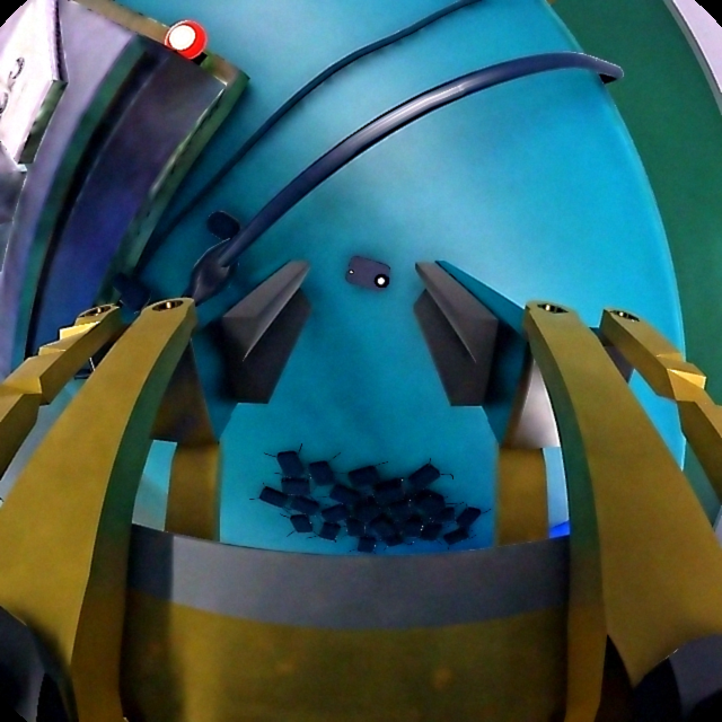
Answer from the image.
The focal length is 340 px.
- Give me the depth of the dark electronic component at 290,459. A rough figure will do. Say it as you would aloud.
- Nineteen centimetres
- Estimate how far the small dark block at 369,275 lies from pixel 346,47 in the physical scene. A rough figure will do. Say it as you would aloud.
- Eleven centimetres
- Estimate the camera's range to the thin black cable at 465,3. A rough figure will do. Say it as you would aloud.
- Nine centimetres
- i need the depth for the small dark block at 369,275
A rough figure will do. Say it as you would aloud.
- Fifteen centimetres
- Would you say pixel 570,131 is behind pixel 411,465, depth-wise, from the camera's view? Yes or no?
- No
- Which is nearer to us in this shot, pixel 499,231 or pixel 704,324?
- Pixel 499,231
- Find the real distance, not the image one, between the dark electronic component at 290,459 and the thin black cable at 465,3. A rough figure will do. Say it as you would aloud.
- Twenty-six centimetres
- What's the depth to pixel 341,170? A rough figure will do. Say it as you would aloud.
- Thirteen centimetres
